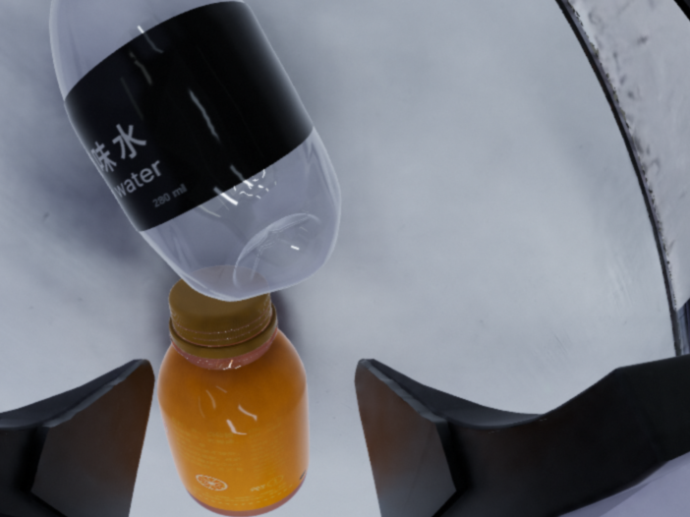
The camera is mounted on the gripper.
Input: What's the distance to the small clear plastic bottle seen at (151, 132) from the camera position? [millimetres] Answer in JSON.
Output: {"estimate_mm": 89}
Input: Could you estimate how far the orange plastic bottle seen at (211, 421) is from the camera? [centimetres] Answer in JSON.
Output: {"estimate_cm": 14.5}
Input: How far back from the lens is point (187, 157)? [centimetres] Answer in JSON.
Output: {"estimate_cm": 9.3}
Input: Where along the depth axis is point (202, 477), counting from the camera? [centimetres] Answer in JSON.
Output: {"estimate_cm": 16.0}
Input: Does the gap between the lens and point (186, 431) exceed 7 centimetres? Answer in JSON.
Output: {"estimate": true}
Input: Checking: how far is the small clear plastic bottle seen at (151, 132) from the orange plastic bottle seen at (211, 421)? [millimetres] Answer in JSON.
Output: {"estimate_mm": 104}
